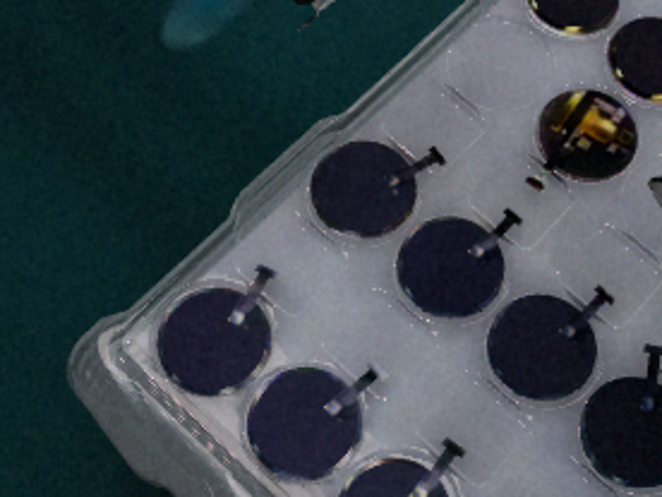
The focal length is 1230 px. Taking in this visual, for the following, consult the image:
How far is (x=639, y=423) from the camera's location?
486mm

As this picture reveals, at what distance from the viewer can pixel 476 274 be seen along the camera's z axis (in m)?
0.51

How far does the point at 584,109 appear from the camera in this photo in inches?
21.25

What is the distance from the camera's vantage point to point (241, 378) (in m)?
0.49

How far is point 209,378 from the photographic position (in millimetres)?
495

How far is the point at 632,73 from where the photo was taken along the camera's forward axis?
545mm

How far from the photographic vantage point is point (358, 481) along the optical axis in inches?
18.86
